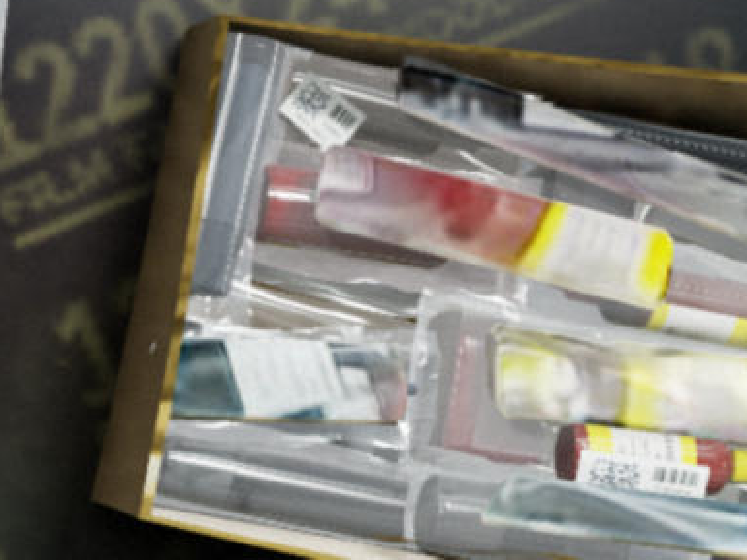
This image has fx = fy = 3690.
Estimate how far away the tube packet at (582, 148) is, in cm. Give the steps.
Real size ≈ 2.2 cm
Endpoints: (572, 176), (593, 122)
Size in the image = √((593 − 572)² + (176 − 122)²) = 58 px
Depth = focal length × real size / size in the image = 3690 × 2.2 / 58 = 140.0 cm
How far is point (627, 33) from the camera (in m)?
1.46
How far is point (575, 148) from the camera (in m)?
1.36
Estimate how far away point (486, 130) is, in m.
1.36
